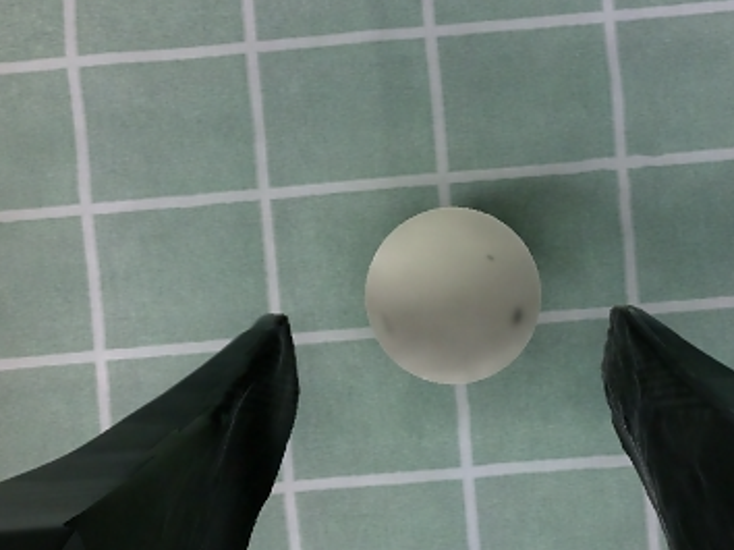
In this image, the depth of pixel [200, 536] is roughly 3 inches.
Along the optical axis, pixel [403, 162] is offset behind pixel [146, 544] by 3 inches.
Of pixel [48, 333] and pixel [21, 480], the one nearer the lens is pixel [21, 480].
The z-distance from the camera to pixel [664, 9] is 5 inches.
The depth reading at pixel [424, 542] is 6 inches.
